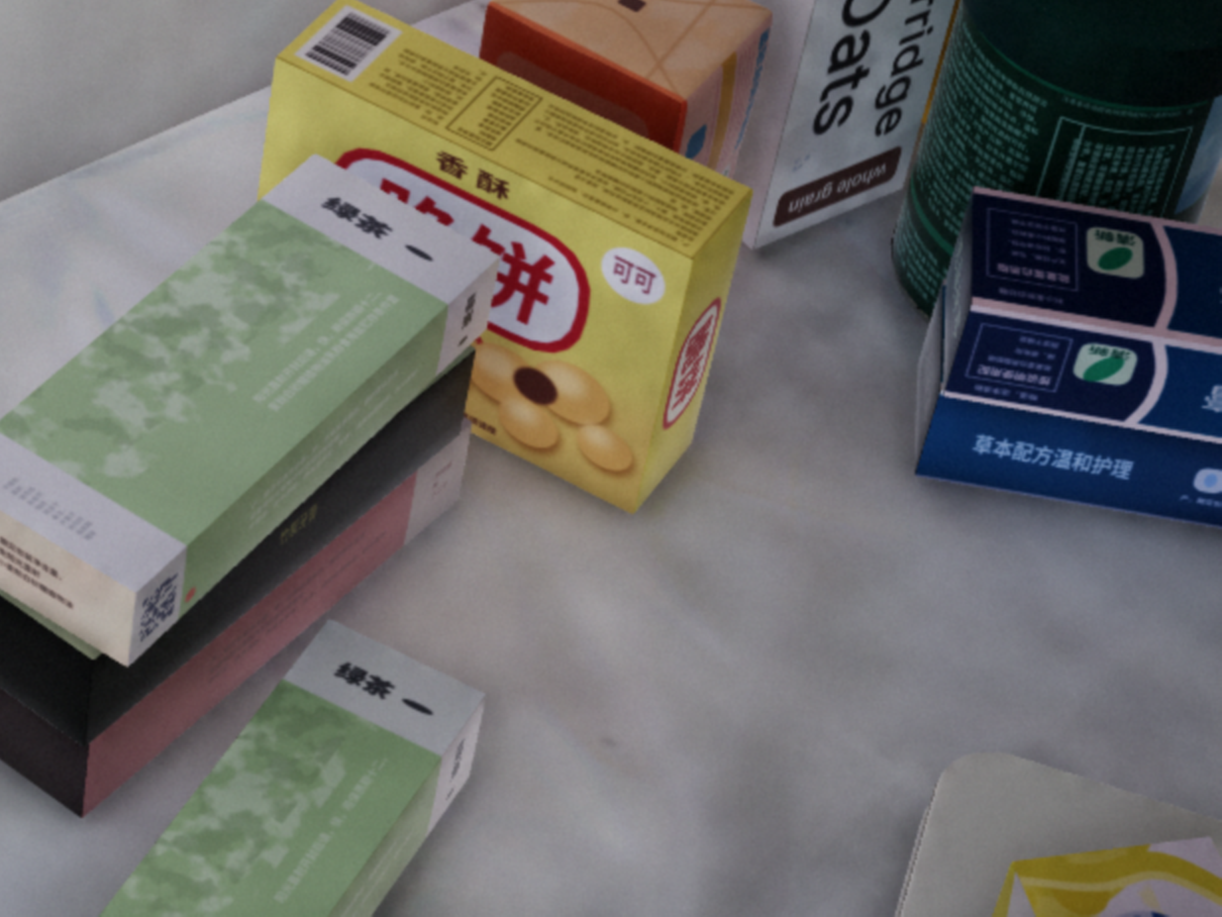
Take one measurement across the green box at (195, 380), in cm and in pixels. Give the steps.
True size ≈ 7.7 cm
Opposite edges: (129, 309), (306, 497)
Size in pixels = √((306 − 129)² + (497 − 309)²) = 258 px
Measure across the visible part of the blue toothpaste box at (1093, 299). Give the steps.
True size ≈ 7.1 cm
Opposite edges: (1074, 417), (1109, 210)
Size in pixels = √((1109 − 1074)² + (417 − 210)²) = 210 px
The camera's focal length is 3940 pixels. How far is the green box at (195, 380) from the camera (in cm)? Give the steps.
Depth = focal length × true size / size in pixels = 3940 × 7.7 / 258 = 117.6 cm
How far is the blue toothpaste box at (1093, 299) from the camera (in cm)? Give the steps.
Depth = focal length × true size / size in pixels = 3940 × 7.1 / 210 = 133.2 cm
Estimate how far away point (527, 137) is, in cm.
124.4
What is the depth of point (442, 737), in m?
1.160
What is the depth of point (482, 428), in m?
1.305
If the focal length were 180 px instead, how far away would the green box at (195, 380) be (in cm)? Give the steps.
Depth = focal length × true size / size in pixels = 180 × 7.7 / 258 = 5.4 cm
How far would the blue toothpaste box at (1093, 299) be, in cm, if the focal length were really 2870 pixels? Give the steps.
Depth = focal length × true size / size in pixels = 2870 × 7.1 / 210 = 97.0 cm
